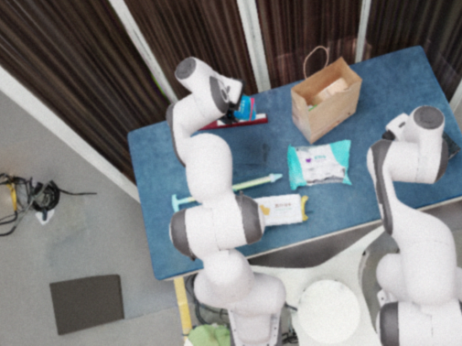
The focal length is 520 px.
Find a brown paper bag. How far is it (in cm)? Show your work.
Location: (320, 114)
Opposite edges: (292, 118), (349, 67)
Size in pixels = √((349 - 292)² + (118 - 67)²) = 76 px
True size ≈ 27.8 cm
Distance from the camera = focal length · true size / size in pixels = 520 · 27.8 / 76 = 190.2 cm
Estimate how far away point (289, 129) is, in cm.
197.2
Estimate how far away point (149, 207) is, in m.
1.948
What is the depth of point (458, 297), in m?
1.321
